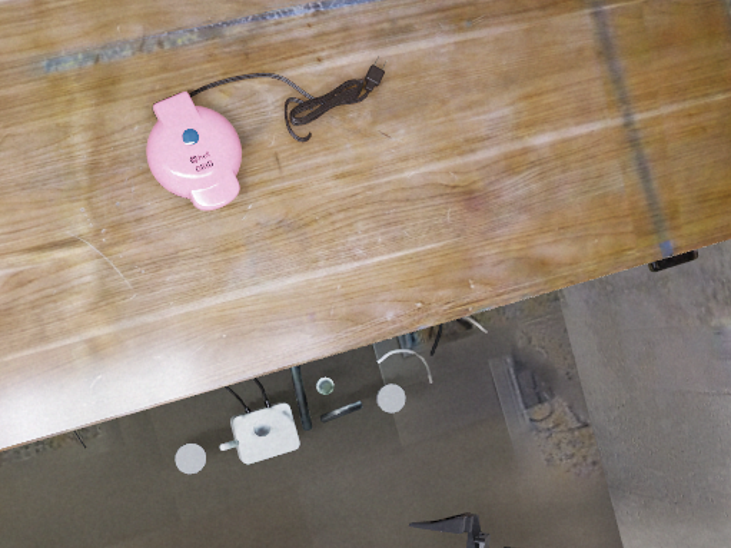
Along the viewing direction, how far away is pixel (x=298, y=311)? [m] Approximately 1.41 m
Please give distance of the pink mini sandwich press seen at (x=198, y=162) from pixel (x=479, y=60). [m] Approximately 0.46 m
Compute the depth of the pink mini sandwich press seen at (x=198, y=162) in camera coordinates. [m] Approximately 1.32 m
